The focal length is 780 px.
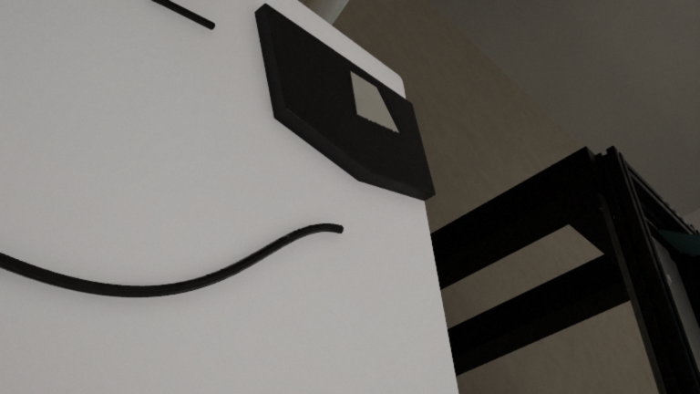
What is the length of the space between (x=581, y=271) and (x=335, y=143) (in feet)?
1.692

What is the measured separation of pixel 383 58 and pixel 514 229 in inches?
64.91

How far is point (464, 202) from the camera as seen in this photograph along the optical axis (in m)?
2.264

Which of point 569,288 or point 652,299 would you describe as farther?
point 569,288

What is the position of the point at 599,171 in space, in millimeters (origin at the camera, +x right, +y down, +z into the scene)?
(224, -23, 699)

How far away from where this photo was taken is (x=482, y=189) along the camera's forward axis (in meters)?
2.414

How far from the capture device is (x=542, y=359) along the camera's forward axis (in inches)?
84.85

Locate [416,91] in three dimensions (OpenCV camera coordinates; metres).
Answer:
(0.206, -0.324, 2.394)

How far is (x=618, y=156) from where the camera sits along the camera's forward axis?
0.696 meters

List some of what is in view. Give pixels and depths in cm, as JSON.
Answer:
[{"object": "black angular block", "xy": [347, 140], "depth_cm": 42.3}, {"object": "cable", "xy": [136, 292], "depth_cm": 27.2}]

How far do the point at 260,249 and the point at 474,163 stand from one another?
2.174 m

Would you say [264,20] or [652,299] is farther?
[652,299]

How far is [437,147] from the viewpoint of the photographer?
7.569ft

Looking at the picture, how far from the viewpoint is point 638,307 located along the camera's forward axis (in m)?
0.624

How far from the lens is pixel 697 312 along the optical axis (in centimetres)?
73.9

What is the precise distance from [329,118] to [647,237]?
0.353 metres

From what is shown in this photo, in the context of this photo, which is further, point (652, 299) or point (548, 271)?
point (548, 271)

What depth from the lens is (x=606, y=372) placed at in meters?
2.455
